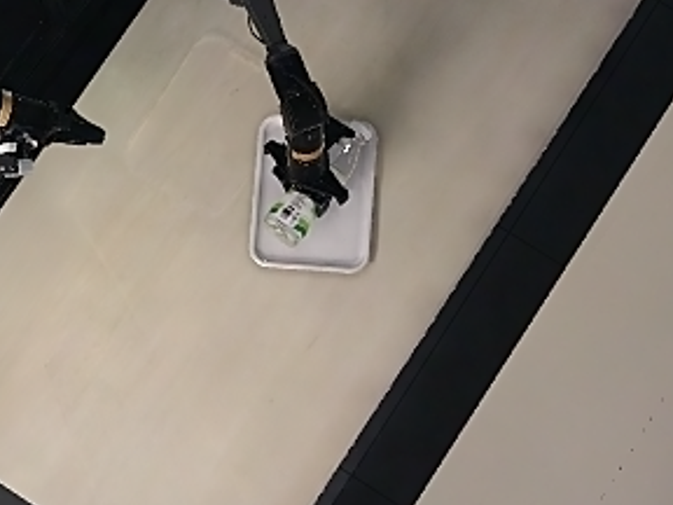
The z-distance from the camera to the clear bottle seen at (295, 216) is 3.03m.
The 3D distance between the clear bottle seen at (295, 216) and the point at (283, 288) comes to 0.14m.
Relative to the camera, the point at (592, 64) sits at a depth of 3.20m.
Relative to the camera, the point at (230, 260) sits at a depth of 3.11m.
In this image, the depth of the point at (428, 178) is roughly 3.15m.
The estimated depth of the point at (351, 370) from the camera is 3.07m.
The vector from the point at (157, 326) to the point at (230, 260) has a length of 0.16m.
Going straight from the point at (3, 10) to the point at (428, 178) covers 0.78m.
